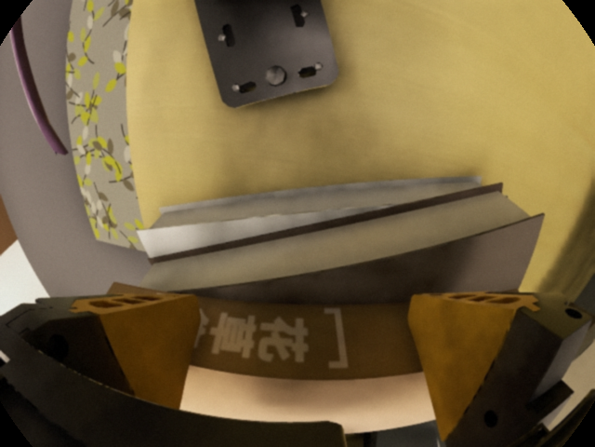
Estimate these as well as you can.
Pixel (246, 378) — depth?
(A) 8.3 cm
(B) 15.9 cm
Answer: (A)
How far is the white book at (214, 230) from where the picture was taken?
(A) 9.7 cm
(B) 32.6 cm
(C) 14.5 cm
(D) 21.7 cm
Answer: (C)
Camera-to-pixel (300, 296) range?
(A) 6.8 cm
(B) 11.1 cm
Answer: (B)
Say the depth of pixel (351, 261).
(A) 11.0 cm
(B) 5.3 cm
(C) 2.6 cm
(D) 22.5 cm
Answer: (A)
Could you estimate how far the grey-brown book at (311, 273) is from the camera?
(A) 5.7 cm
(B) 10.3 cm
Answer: (B)
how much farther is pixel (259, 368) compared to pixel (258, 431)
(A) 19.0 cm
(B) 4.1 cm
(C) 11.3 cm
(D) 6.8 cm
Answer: (D)
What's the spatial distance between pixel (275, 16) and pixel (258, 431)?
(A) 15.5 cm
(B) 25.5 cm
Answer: (A)
